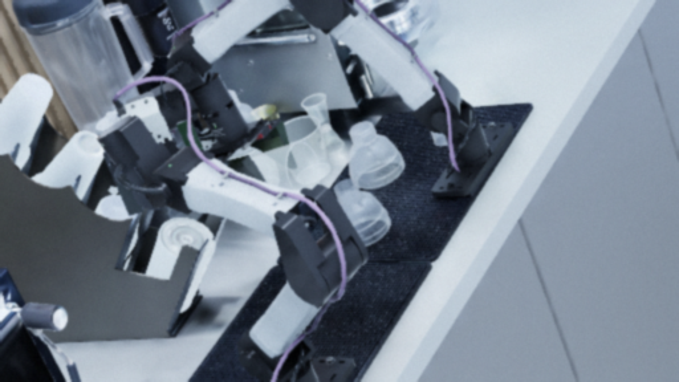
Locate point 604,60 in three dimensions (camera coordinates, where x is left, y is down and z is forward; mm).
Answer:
(-464, -229, 3301)

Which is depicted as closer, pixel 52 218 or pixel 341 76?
pixel 52 218

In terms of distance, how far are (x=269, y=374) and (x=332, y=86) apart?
895mm

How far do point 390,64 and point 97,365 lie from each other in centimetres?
67.1

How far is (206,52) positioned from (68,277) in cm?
42.1

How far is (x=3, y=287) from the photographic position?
2.626 m

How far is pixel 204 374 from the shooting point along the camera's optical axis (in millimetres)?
2864

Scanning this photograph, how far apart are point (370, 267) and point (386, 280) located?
60mm

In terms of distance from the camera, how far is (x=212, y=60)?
3.009m

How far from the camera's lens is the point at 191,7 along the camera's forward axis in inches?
134.28

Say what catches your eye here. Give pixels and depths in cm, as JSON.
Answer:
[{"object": "clear container", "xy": [365, 166], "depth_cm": 314.4}]

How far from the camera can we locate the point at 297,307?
247.1 centimetres

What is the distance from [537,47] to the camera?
3.416m

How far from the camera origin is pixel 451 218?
2.997 metres

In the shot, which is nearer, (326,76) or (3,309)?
(3,309)

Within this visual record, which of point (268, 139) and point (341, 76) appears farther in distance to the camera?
point (341, 76)

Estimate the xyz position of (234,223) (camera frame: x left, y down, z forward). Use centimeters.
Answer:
(18.2, 5.6, 325.3)

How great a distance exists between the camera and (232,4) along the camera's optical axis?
297.8 cm
